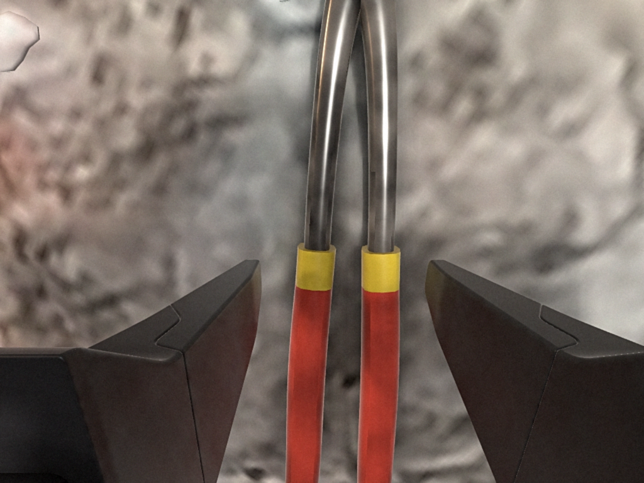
Hey, is point [100, 85] within 9 in of your fingertips right now? Return a boolean. True
aim check on point [432, 433], tolerance 2 in
Return a boolean. False
What forward distance along the tool axis separates the fingertips from point [251, 25] in inches? 1.5 in
